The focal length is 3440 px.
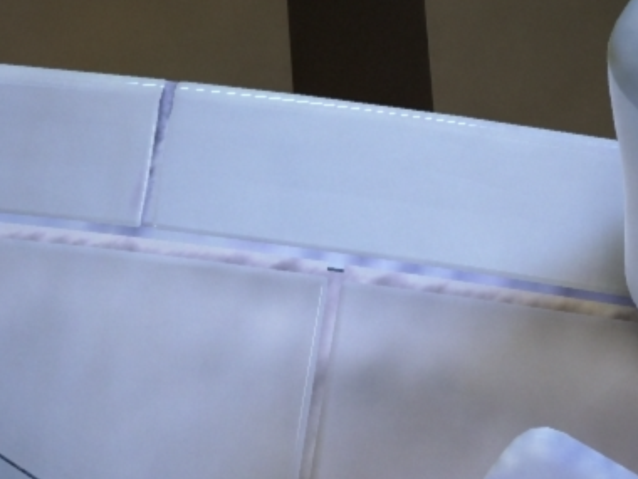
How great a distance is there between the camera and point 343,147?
82.2 centimetres

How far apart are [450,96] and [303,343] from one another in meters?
1.011

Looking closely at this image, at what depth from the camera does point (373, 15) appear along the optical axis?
1.703 meters

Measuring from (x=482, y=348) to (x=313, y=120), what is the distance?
0.071m

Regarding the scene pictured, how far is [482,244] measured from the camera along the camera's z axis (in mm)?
812

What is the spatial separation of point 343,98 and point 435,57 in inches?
5.55

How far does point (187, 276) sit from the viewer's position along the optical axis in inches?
32.10

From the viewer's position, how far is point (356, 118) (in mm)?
824

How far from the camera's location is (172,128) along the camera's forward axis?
82.8 cm

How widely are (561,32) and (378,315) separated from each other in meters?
1.023

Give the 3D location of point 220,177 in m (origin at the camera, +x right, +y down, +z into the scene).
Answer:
(-0.024, -0.015, 0.824)

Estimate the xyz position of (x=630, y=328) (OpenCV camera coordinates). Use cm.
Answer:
(7.3, 2.1, 80.1)

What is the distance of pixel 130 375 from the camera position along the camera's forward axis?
808 mm

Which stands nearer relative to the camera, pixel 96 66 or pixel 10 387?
pixel 10 387

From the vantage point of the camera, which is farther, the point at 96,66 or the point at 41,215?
the point at 96,66

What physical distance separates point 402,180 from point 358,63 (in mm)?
880

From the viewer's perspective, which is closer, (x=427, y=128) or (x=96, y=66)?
(x=427, y=128)

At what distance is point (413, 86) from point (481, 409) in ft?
2.947

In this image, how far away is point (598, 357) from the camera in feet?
2.622

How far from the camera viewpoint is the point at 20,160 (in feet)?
2.723

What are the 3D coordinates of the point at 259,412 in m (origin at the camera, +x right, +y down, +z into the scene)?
(-0.014, 0.040, 0.802)
